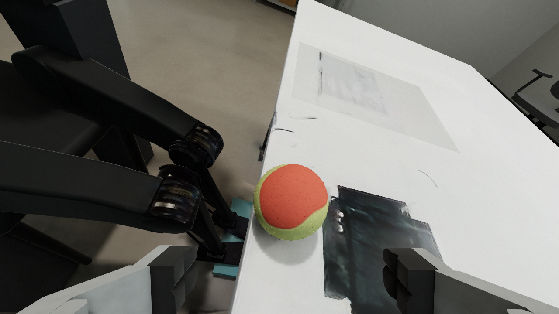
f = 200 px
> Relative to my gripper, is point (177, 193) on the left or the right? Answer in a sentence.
Point (177, 193) lies to the gripper's left.
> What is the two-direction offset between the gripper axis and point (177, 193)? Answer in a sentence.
To line the gripper up with point (177, 193) in its own frame, it should move 0.22 metres to the left and 0.05 metres down.
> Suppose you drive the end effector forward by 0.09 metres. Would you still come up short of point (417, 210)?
Yes.
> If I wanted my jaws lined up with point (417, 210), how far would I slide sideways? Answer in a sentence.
To line the gripper up with point (417, 210), it needs to move 0.17 metres to the right.
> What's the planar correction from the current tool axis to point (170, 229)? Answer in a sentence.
The alignment correction needed for point (170, 229) in gripper coordinates is 0.24 metres to the left and 0.12 metres down.
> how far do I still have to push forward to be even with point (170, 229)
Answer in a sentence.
Counting only the direction the gripper points, point (170, 229) is ahead of the jaw tips by 0.31 metres.
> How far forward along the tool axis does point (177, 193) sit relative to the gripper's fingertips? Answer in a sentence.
The remaining forward travel before the fingers are even with point (177, 193) is 0.31 metres.
